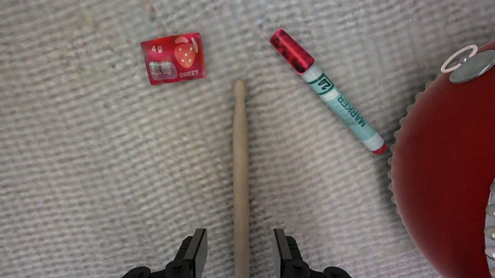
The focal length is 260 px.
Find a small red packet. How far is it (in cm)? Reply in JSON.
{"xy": [174, 63], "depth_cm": 23.3}
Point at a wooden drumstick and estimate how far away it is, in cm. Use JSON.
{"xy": [240, 86], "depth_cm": 23.3}
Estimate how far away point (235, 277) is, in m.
0.264
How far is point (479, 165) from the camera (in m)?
0.147
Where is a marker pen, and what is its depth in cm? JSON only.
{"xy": [310, 74], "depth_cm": 22.8}
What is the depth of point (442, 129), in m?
0.171
